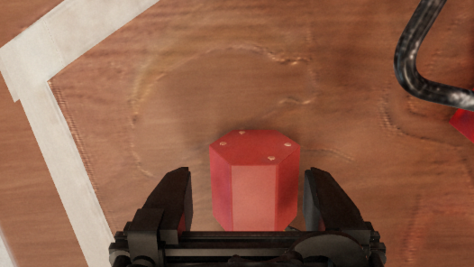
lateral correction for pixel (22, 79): Left 11.0 cm.
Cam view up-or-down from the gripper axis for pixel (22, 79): Up.
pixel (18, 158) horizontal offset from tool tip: Left 12.3 cm.
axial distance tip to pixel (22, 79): 2.8 cm.
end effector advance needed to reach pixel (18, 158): 2.9 cm.
